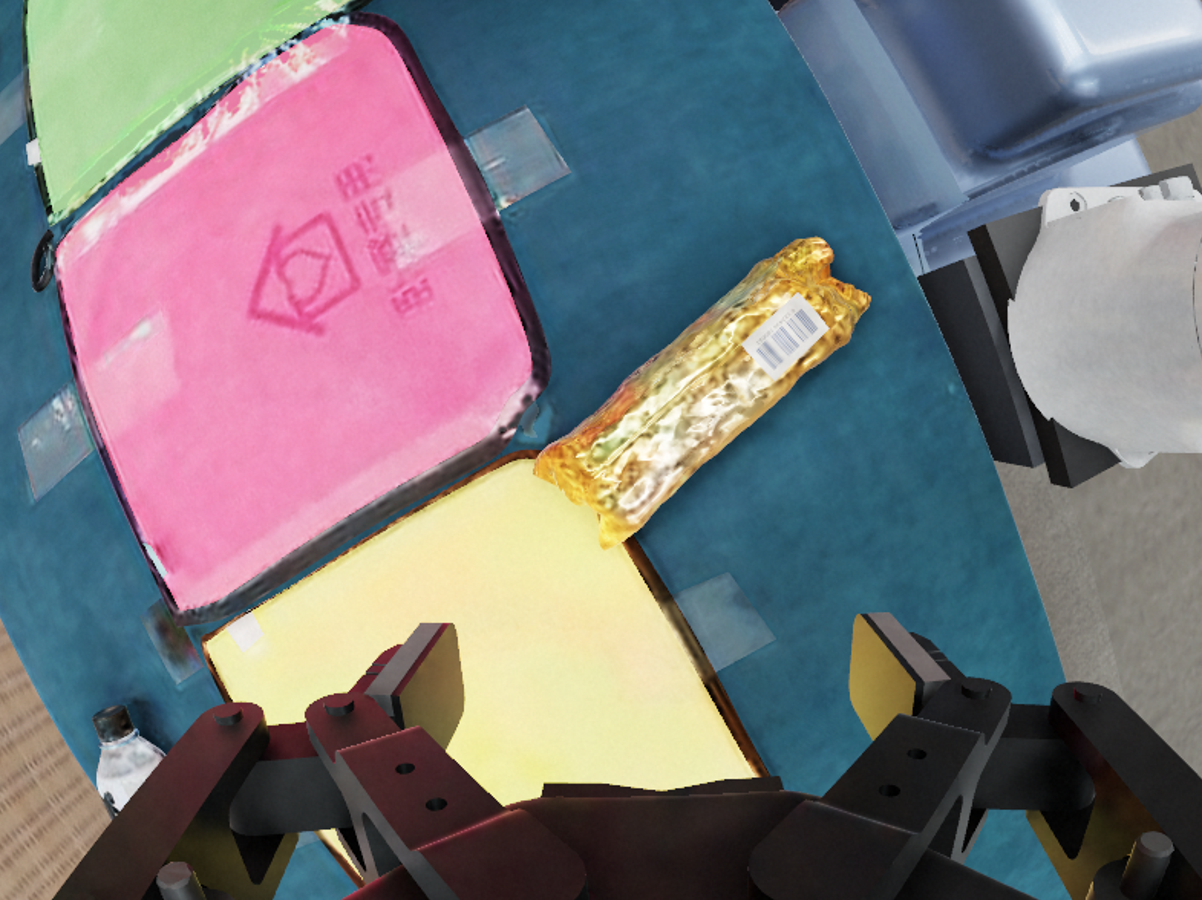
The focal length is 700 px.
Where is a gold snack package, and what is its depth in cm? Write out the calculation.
Location: (761, 320)
Edge pixels: (669, 345), (742, 430)
Size in the image = sqrt((742 - 669)**2 + (430 - 345)**2) = 112 px
Physical size ~ 5.8 cm
Depth = focal length * physical size / size in the image = 700 * 5.8 / 112 = 36.2 cm
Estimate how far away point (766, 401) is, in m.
0.341
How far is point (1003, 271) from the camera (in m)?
0.370
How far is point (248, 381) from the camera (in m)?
0.347
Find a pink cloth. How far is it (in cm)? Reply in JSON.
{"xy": [331, 238], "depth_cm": 34.3}
